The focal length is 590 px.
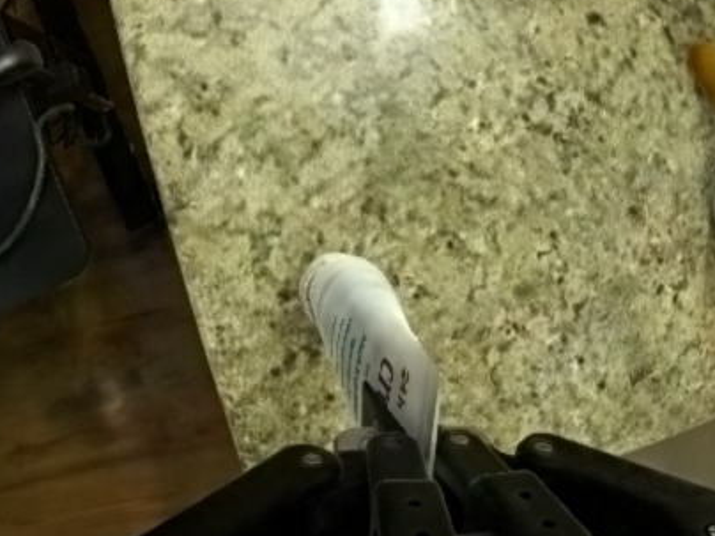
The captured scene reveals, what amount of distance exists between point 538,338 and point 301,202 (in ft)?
0.562

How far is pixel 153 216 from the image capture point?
105.6 cm

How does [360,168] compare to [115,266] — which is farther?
[115,266]

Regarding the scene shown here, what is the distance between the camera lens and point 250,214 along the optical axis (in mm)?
320

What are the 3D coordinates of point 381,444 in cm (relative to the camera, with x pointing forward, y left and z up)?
(12.1, -0.5, -3.7)

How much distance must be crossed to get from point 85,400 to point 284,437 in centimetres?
100.5

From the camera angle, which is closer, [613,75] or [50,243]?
[613,75]

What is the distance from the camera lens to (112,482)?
3.999ft

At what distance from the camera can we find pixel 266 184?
318mm

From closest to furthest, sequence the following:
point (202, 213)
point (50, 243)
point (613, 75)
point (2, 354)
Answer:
point (202, 213)
point (613, 75)
point (50, 243)
point (2, 354)

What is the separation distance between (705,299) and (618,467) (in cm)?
33.6

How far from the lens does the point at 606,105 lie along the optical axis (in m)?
0.341

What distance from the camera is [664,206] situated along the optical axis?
361 millimetres

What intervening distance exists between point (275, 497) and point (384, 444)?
0.097 feet

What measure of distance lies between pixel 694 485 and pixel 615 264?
0.281 m

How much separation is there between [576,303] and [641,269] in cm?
5.5

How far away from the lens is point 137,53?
293 millimetres

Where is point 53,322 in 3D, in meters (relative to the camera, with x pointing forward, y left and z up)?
(1.129, 0.638, -0.107)

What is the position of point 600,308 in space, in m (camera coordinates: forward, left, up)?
(0.368, -0.161, -0.024)

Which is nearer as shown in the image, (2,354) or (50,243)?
(50,243)

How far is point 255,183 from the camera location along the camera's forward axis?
0.317m

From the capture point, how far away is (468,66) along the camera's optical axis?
32.3 cm

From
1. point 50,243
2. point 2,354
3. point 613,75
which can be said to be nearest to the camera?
point 613,75
